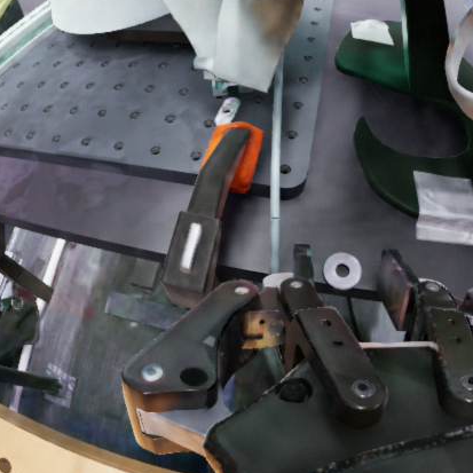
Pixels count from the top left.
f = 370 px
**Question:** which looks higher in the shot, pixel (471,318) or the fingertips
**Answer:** The fingertips

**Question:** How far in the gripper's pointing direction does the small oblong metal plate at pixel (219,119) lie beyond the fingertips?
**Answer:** ~62 millimetres

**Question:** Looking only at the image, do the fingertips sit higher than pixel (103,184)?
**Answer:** No

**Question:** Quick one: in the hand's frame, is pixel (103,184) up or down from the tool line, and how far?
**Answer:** Up: 30 millimetres

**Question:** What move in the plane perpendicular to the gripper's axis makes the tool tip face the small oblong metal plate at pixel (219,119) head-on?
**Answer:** Left: 67 millimetres and up: 65 millimetres

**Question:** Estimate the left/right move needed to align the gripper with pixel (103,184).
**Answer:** Left: 138 millimetres

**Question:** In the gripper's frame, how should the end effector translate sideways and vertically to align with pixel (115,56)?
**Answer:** Left: 160 millimetres and up: 118 millimetres

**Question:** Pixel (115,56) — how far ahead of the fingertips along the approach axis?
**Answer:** ~116 millimetres

